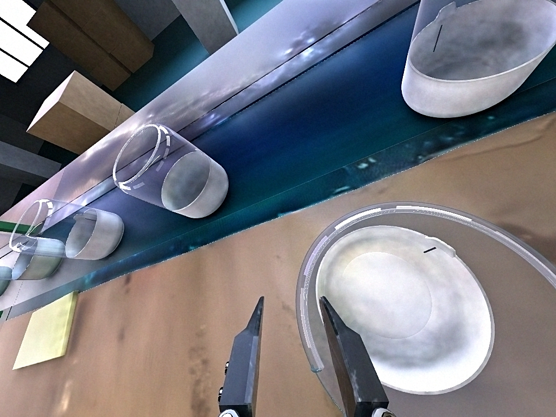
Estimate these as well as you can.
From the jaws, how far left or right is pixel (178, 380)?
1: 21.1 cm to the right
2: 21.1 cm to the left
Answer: 2
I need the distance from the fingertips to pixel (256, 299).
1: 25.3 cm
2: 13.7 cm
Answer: 1
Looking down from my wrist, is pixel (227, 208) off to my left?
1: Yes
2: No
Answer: 1
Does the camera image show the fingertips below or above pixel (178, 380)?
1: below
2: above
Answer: 2
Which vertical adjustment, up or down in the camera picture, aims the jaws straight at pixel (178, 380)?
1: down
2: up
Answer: 1
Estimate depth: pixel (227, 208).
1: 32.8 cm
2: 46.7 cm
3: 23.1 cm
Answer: 2
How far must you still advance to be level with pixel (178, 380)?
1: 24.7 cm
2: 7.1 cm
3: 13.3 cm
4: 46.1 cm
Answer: 3
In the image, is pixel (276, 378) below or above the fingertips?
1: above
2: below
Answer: 2
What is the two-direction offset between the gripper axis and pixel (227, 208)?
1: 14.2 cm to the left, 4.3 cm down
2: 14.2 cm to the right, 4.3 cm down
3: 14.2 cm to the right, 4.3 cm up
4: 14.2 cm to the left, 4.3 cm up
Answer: 1
